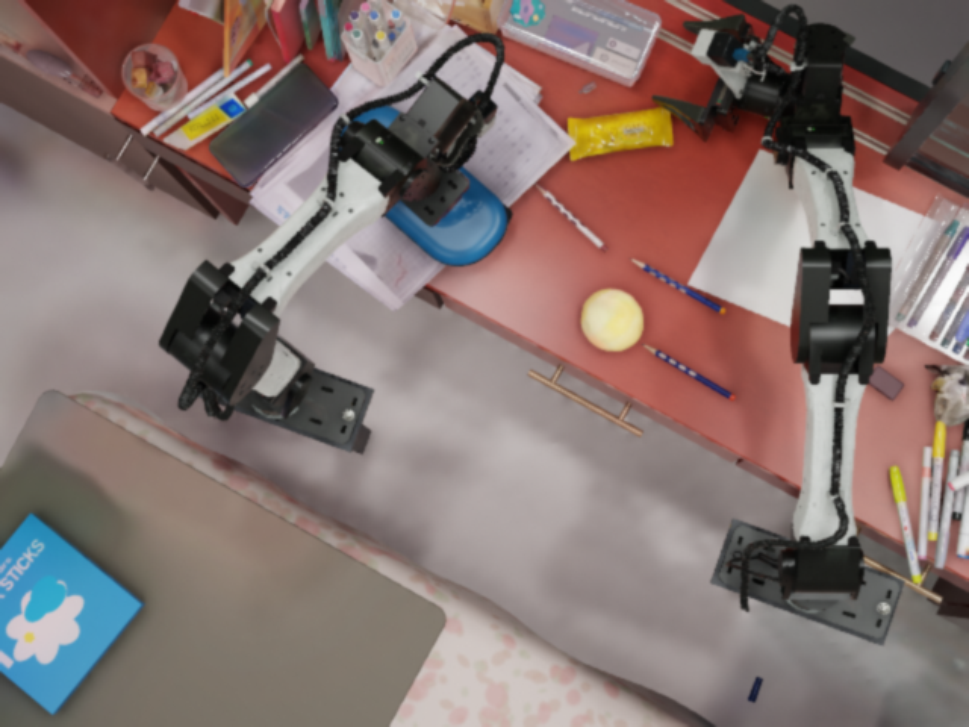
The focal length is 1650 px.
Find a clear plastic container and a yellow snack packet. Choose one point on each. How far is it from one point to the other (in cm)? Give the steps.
Clear plastic container: at (165, 78), depth ≈ 195.8 cm
Yellow snack packet: at (641, 132), depth ≈ 197.4 cm
Difference across the image ≈ 57.0 cm
Depth difference = 197.4 - 195.8 = 1.6 cm
Straight-line distance = √(difference across the image² + depth difference²) = √(57.0² + 1.6²) = 57.0 cm
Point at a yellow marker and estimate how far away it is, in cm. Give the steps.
Location: (934, 503)
Edges: (931, 540), (940, 421)
Apparent span = √((940 - 931)² + (540 - 421)²) = 119 px
Real span ≈ 13.9 cm
Depth = focal length · real span / apparent span = 1650 · 13.9 / 119 = 192.7 cm
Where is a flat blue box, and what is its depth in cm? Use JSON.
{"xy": [67, 603], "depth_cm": 224.5}
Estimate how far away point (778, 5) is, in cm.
278.4
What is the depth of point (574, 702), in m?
2.229
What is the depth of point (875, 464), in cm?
192.8
